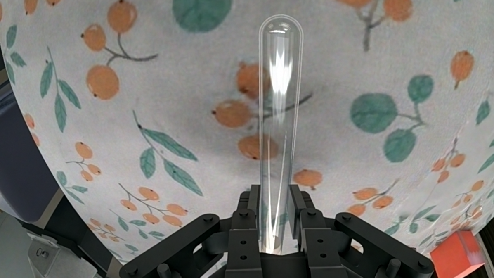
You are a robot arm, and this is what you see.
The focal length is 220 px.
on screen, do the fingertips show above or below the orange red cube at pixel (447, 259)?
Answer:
above
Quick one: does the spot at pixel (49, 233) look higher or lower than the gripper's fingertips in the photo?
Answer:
lower
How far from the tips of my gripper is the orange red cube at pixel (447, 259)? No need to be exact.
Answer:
13 inches
